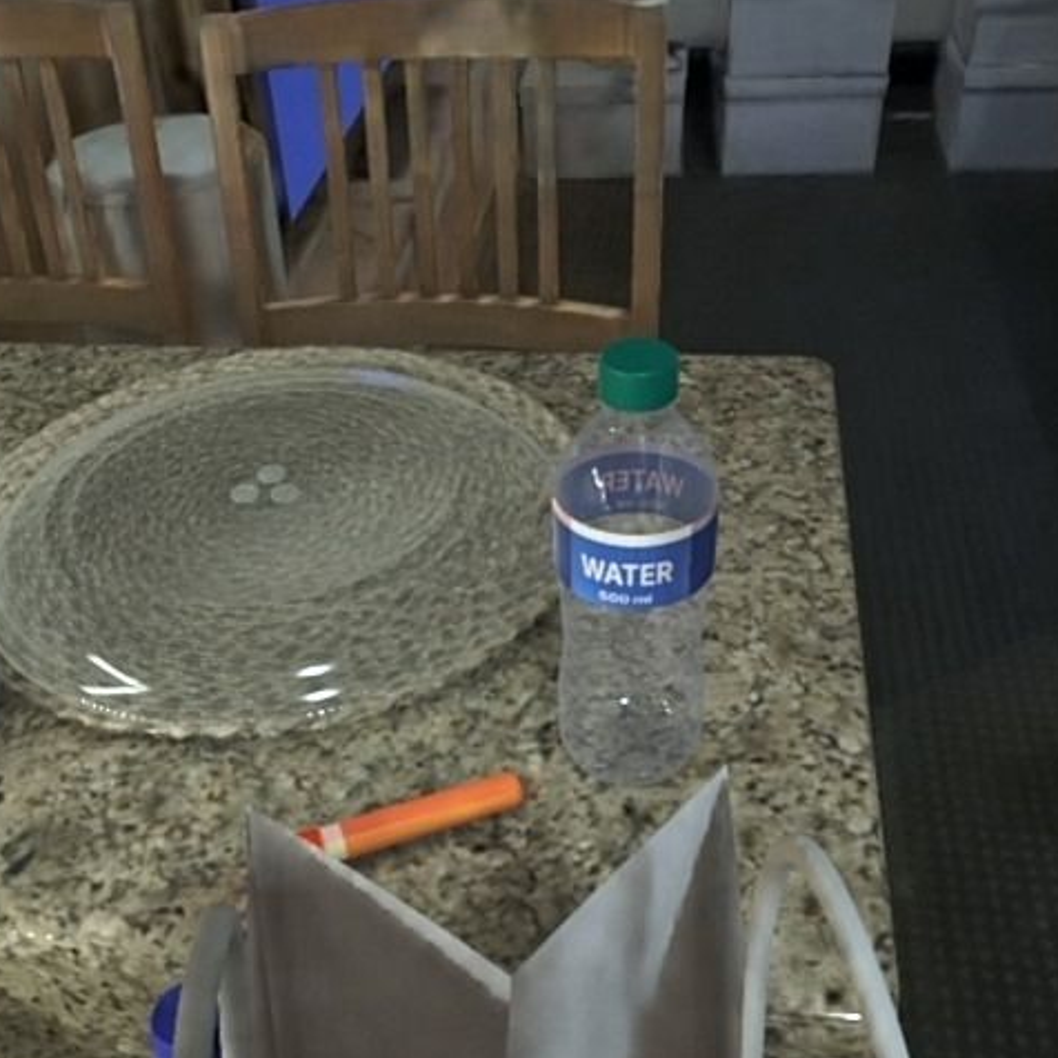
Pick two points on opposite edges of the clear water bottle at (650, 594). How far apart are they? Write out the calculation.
True size ≈ 5.9 cm
Edges: (560, 594), (709, 594)
Size in pixels = 709 − 560 = 149 px
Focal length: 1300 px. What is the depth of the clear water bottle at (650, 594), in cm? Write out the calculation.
Depth = focal length × true size / size in pixels = 1300 × 5.9 / 149 = 51.5 cm
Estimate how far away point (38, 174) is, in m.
1.482
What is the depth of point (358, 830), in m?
0.551
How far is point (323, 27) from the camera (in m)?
1.294
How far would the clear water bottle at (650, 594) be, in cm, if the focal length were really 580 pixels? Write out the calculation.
Depth = focal length × true size / size in pixels = 580 × 5.9 / 149 = 23.0 cm
